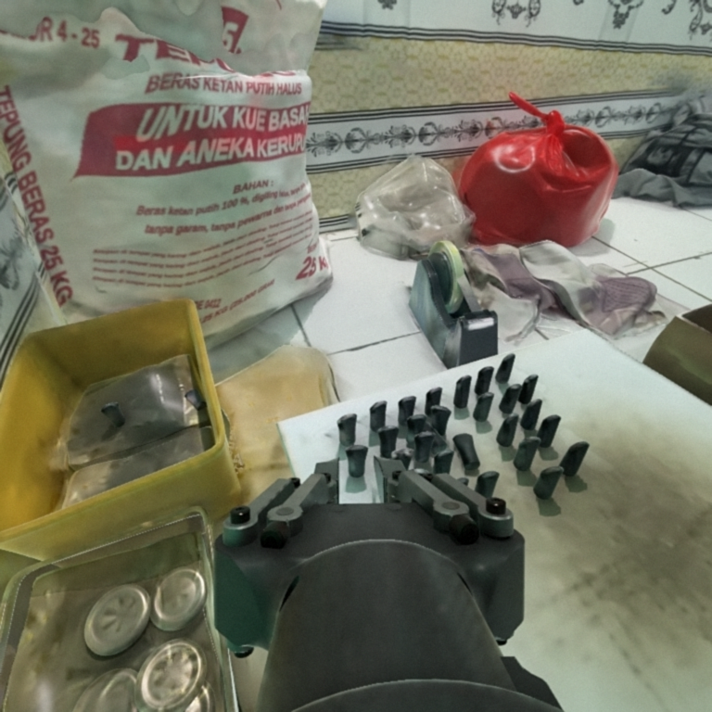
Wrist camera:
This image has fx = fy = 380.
Question: closer one? the red plastic bag at (x=522, y=193) / the round disc at (x=111, y=624)
Return JSON.
Answer: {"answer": "round disc"}

Question: Please give distance of the round disc at (x=111, y=624) from the small dark cylinder at (x=359, y=454). (Unit: centimetres) No need to be exact. Return JSON.
Answer: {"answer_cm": 19}

Question: 7 centimeters — is the point at (x=556, y=684) closer than that to the camera? Return JSON.
Answer: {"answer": false}

Question: What depth does the camera see the small dark cylinder at (x=359, y=454) at, in centimetres? No need to be exact. Return JSON.
Answer: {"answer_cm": 23}

Question: Camera distance of the point at (x=289, y=66), in centimetres? No need to be exact. Return JSON.
Answer: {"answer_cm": 44}

Question: What margin of depth does the point at (x=263, y=97) have over the point at (x=613, y=462), in centimetres? No need to be exact. Return JSON.
Answer: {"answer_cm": 12}

Question: Seen from the camera, which is farther off, the point at (x=559, y=512) or the point at (x=286, y=415)? Return JSON.
Answer: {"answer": "point at (x=286, y=415)"}

